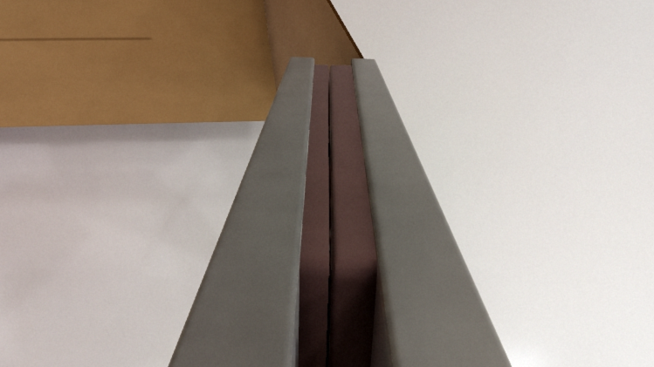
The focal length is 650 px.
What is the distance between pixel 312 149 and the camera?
0.203 ft

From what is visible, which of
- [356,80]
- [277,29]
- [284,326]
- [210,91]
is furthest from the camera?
[210,91]

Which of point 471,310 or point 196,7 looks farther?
point 196,7

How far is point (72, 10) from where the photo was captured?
5.70 inches

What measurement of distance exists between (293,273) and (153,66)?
0.13m

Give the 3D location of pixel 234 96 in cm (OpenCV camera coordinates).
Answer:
(-2.5, -2.3, 17.4)

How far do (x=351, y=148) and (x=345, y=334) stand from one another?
0.072 ft

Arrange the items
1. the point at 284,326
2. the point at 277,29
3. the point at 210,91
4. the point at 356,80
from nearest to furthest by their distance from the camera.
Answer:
the point at 284,326 → the point at 356,80 → the point at 277,29 → the point at 210,91

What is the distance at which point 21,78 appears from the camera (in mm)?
164

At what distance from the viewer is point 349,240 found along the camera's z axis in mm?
46

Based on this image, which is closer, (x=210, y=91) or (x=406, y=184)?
(x=406, y=184)

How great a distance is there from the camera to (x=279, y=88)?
78 millimetres

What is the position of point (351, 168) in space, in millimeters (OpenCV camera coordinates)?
(2, -1, 58)

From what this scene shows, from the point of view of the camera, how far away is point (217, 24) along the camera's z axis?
150mm

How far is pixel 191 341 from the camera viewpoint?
0.03 meters

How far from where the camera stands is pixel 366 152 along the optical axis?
60mm

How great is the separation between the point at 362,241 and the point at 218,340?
0.01 metres

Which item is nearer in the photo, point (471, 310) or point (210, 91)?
point (471, 310)

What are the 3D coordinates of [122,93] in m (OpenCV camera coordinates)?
(-0.054, -0.024, 0.171)

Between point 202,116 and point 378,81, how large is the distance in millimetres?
108

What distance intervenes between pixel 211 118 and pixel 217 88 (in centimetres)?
1.4

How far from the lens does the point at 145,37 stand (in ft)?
0.50
